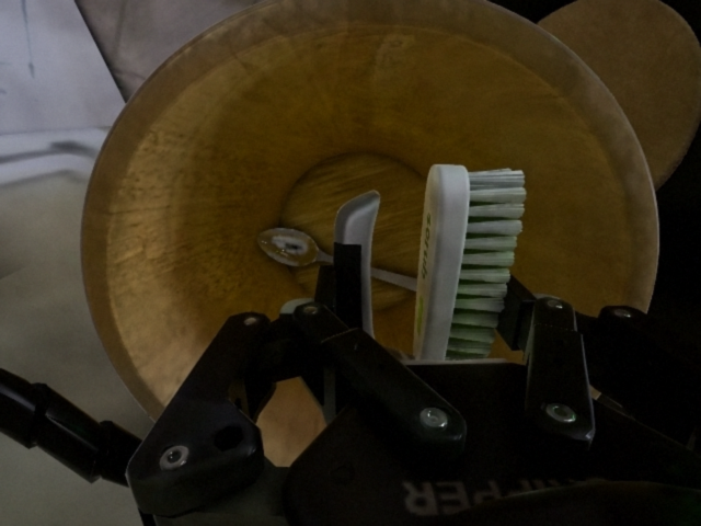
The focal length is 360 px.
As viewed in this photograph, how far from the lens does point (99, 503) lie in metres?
0.238

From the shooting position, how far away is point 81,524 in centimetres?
22.5

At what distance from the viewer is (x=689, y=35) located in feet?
0.900

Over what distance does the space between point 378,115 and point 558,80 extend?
120 millimetres

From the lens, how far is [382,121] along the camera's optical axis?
0.257 meters

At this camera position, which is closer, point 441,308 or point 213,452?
point 213,452

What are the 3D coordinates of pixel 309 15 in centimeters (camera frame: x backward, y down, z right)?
(-14.7, -10.0, -1.7)

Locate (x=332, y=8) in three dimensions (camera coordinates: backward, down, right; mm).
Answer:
(-146, -102, -7)

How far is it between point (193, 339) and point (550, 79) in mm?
260

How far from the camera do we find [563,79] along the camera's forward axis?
157mm

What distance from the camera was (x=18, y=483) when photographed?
0.749 ft

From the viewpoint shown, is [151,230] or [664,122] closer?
[151,230]

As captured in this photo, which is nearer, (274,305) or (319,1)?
(319,1)

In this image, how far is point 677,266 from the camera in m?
0.360

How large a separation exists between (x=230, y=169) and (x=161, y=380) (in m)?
0.144

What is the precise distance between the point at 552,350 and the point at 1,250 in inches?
20.29

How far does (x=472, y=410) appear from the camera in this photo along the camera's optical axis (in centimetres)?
8.1

